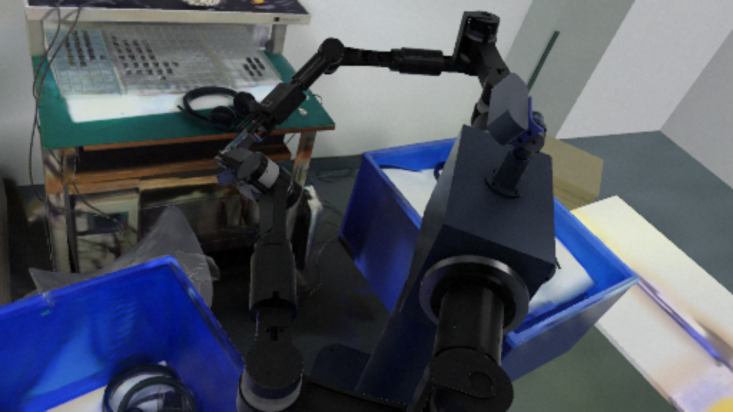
Prompt: Work out how far the clear tray at (x=188, y=50) is from the camera's viewpoint. Tell me briefly.
Response: About 5.7 feet.

Prompt: camera to the spot at pixel (x=202, y=223) distance pls
Tell me briefly.
Response: 6.5 feet, roughly.

Prompt: From this vantage point, how far off is the spot at pixel (x=441, y=142)? Tell me briefly.
Response: 6.1 feet.

Prompt: Compute the depth of the black headphones at (x=224, y=115) in camera coordinates. Tell me briefly.
Response: Estimated at 4.9 feet.

